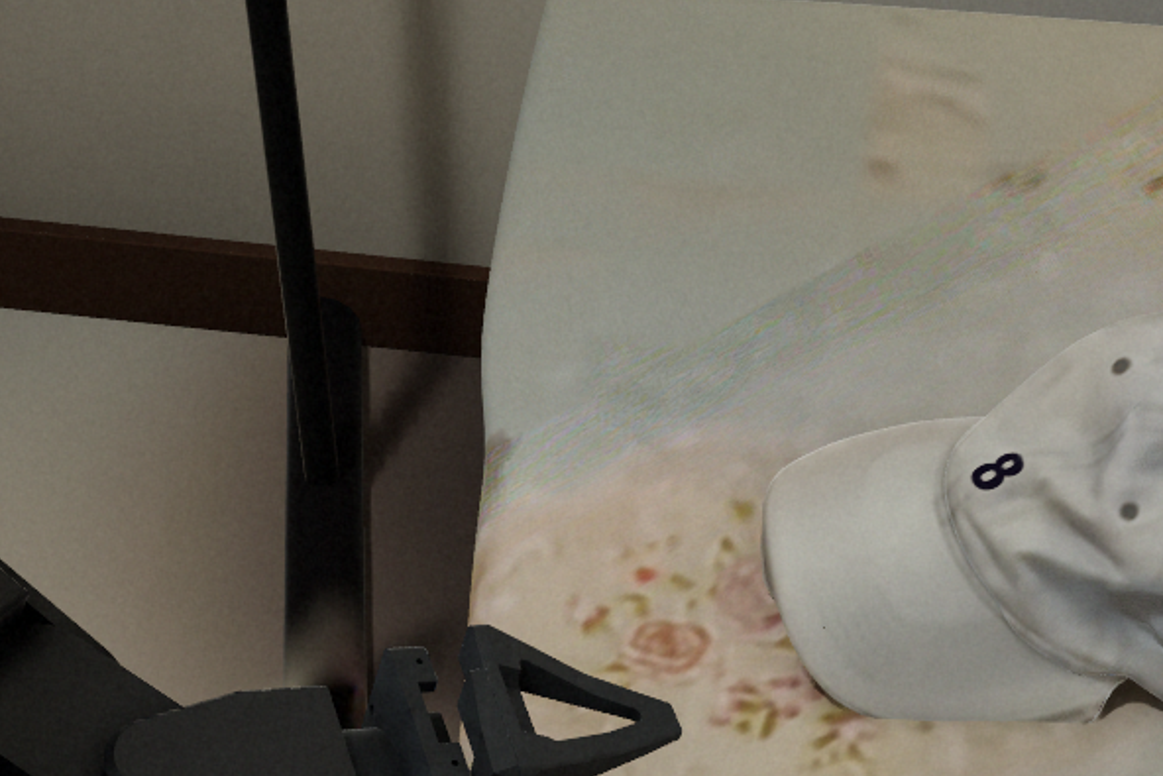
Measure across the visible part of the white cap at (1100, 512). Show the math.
True span: about 16.3 cm
Opposite edges: (1095, 720), (1105, 328)
Span in pixels = sqrt((1105 - 1095)^2 + (720 - 328)^2) = 392 px
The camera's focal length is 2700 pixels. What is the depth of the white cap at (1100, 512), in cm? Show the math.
Depth = focal length * true span / span in pixels = 2700 * 16.3 / 392 = 112.3 cm
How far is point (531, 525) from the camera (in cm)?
119.0
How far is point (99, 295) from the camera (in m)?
2.012
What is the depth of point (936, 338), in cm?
128.0
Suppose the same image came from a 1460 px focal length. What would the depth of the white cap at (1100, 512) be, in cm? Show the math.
Depth = focal length * true span / span in pixels = 1460 * 16.3 / 392 = 60.7 cm
